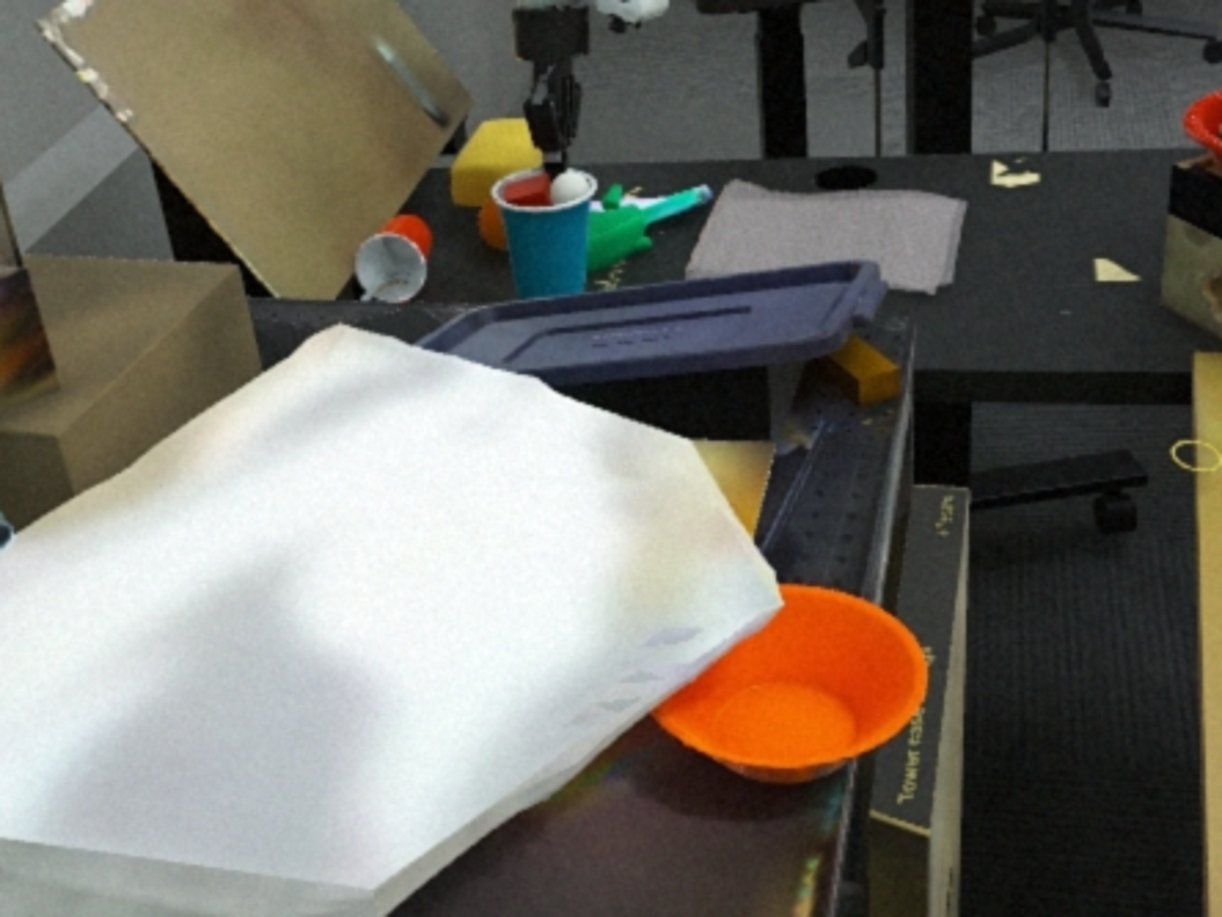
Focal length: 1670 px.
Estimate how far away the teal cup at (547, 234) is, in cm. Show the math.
True size: about 7.9 cm
Edge pixels: (506, 234), (588, 234)
Apparent size = 588 - 506 = 82 px
Distance from the camera = focal length * true size / apparent size = 1670 * 7.9 / 82 = 160.9 cm
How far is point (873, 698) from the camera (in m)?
0.981
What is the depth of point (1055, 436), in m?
2.713
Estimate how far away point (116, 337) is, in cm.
119.8
